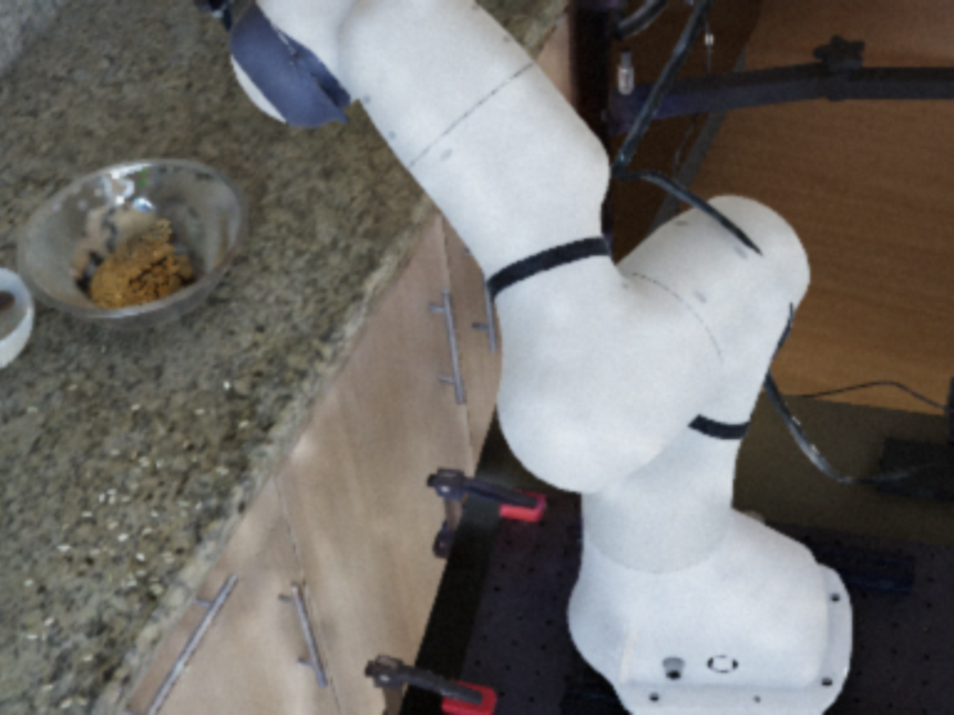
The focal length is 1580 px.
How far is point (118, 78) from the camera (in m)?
1.929
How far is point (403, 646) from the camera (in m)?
2.087
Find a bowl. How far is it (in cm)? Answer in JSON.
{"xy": [122, 194], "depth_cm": 170.9}
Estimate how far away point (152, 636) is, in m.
1.376
